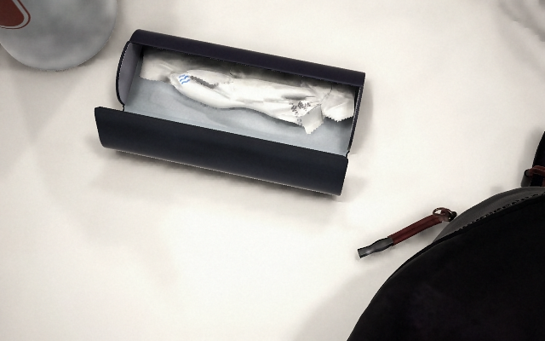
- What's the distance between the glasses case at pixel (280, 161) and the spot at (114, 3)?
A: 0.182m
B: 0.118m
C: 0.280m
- A
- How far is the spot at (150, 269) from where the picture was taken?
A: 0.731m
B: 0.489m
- B
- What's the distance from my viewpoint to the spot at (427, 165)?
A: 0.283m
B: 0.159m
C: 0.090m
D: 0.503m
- D
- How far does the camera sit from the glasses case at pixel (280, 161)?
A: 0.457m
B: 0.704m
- A
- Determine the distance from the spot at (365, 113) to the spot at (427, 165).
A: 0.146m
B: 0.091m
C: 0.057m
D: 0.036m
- C
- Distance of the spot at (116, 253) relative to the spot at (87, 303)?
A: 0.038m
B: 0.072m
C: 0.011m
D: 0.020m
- A
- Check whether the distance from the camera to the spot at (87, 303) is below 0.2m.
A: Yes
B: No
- B
